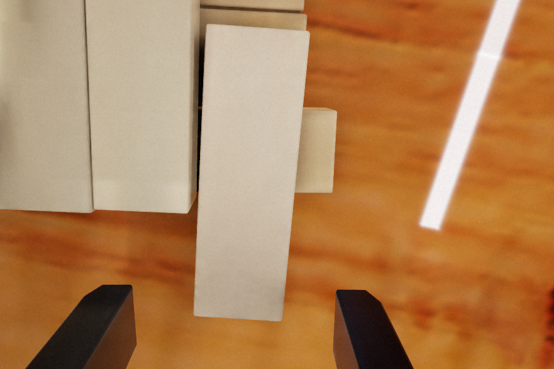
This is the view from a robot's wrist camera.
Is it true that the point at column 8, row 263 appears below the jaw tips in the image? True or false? False
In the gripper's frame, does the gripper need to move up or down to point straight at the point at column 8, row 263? Down
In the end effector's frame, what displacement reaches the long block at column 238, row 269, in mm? Right 0 mm, up 6 mm, forward 13 mm
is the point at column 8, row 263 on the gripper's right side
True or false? False
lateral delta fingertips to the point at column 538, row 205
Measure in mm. Right 112 mm
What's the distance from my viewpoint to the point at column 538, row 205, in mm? 139 mm
